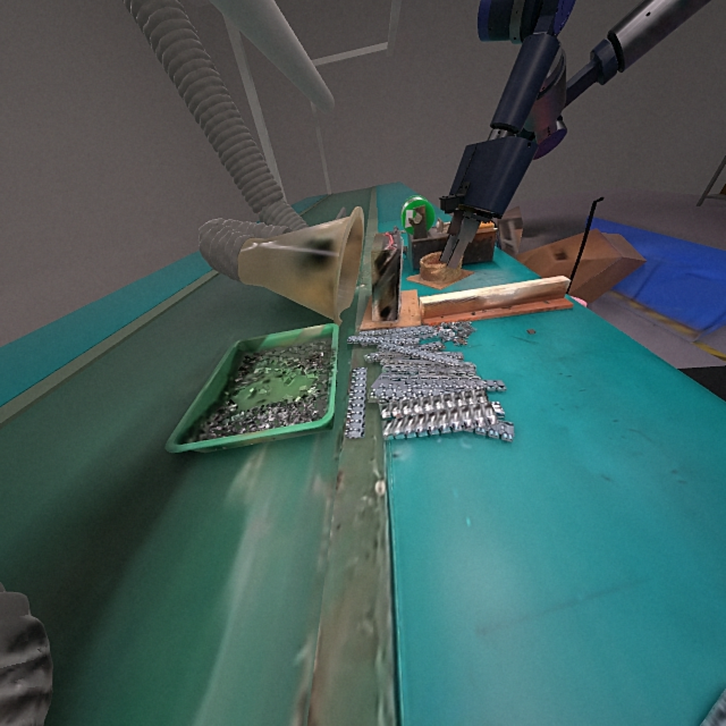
### Please report the distance between the lens and the wooden fixture at x=446, y=306. (Unit: m) Tell me briefly.
About 0.385 m from the camera.

### How far back is the wooden board at x=406, y=303 relative to the component strip at x=383, y=408, as seen by the camera (m)? Tell me briefly.
Around 0.197 m deeper.

### Depth of the round brown container at x=431, y=270 from the viewer (m)? Tell me briefly.
Close to 0.504 m.

